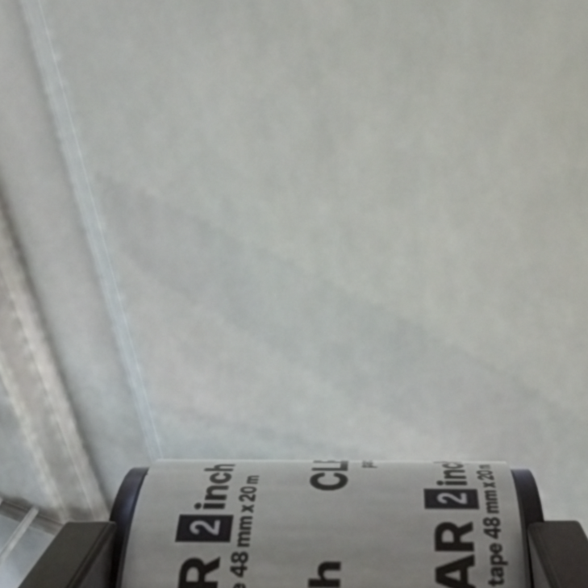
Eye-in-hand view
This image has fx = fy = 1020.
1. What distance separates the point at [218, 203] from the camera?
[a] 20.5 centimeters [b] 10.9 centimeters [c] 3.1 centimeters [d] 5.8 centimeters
[a] 20.5 centimeters
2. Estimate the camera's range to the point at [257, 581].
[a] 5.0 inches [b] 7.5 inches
[a] 5.0 inches
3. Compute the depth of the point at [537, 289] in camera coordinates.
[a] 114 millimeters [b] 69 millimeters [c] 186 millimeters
[c] 186 millimeters
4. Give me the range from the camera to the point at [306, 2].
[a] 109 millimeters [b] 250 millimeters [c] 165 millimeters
[c] 165 millimeters
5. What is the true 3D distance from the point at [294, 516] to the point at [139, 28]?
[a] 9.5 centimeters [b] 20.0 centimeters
[a] 9.5 centimeters
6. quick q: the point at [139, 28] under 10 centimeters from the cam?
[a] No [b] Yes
[a] No
